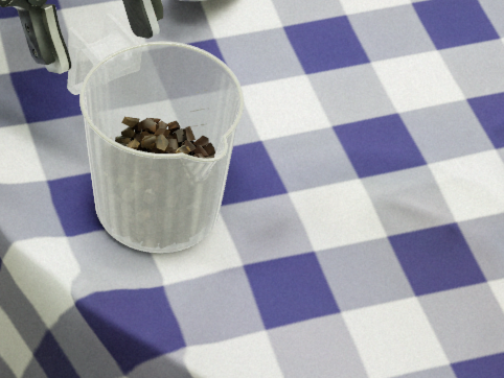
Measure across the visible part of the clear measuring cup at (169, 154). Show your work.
True span ≈ 11.0 cm
Endpoints: (144, 42), (191, 246)
Apparent span = √((191 − 144)² + (246 − 42)²) = 209 px
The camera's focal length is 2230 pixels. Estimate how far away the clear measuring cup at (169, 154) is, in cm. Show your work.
Depth = focal length × true span ÷ apparent span = 2230 × 11.0 ÷ 209 = 117.4 cm
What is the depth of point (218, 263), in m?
1.176
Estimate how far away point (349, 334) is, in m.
1.146
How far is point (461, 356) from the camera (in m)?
1.139
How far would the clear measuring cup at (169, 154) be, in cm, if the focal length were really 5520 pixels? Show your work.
Depth = focal length × true span ÷ apparent span = 5520 × 11.0 ÷ 209 = 290.5 cm
